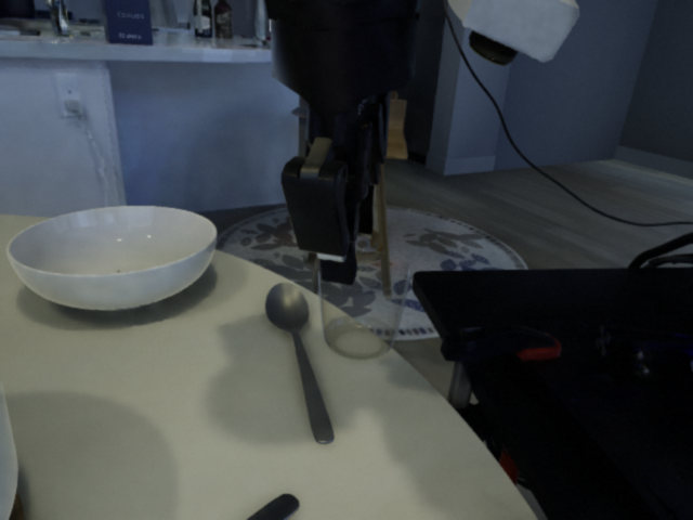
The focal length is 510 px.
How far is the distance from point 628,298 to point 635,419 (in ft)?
0.814

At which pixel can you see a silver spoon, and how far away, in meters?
[290,301], 0.470 meters

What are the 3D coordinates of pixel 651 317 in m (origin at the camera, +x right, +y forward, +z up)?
(0.302, 0.502, -0.057)

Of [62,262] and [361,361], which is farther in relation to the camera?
[62,262]

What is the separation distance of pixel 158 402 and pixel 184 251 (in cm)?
22.1

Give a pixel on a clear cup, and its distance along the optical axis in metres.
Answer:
(369, 313), 0.379 metres

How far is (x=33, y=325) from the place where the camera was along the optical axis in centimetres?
42.8

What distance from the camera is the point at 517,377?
0.420 metres

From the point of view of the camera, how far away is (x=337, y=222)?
25.2 centimetres

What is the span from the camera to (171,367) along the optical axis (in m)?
0.386

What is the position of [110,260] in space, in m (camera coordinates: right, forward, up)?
(-0.245, 0.527, -0.001)

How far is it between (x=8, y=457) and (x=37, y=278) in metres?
0.214

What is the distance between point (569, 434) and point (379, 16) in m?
0.306

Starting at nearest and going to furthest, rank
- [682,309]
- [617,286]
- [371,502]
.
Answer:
[371,502] < [682,309] < [617,286]

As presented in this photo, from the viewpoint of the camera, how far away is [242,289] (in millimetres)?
509

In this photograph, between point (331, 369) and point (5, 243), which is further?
point (5, 243)

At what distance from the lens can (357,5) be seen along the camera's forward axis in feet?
0.711

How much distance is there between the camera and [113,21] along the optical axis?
4.376 feet

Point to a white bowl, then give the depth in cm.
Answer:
[85, 265], 50.9 cm

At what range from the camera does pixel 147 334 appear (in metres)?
0.426
